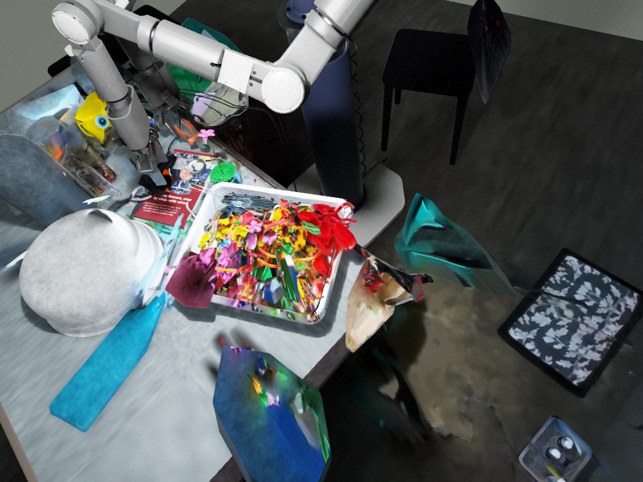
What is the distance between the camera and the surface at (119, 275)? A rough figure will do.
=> 34 inches
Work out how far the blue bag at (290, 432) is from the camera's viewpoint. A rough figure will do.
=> 29 inches
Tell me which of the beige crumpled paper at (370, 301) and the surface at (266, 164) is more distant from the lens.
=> the surface at (266, 164)
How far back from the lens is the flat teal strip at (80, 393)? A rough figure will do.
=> 33 inches
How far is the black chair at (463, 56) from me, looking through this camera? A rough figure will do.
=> 61 inches
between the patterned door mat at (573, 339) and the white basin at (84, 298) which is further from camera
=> the patterned door mat
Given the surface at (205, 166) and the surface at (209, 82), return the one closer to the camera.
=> the surface at (205, 166)
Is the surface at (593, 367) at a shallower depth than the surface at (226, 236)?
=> no
